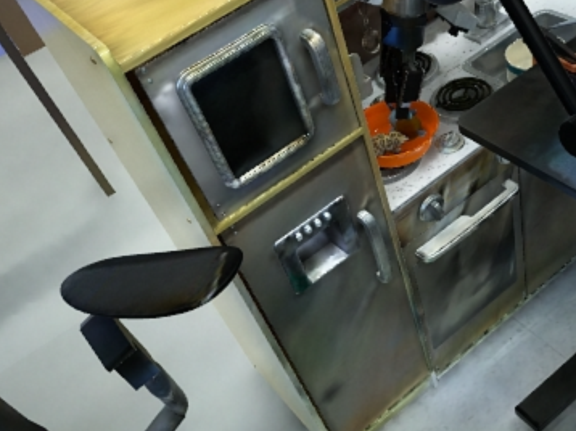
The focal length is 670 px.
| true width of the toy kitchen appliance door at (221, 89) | 24.6 cm |
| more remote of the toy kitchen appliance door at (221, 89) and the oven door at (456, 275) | The oven door |
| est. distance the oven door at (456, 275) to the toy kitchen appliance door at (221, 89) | 69.1 cm |
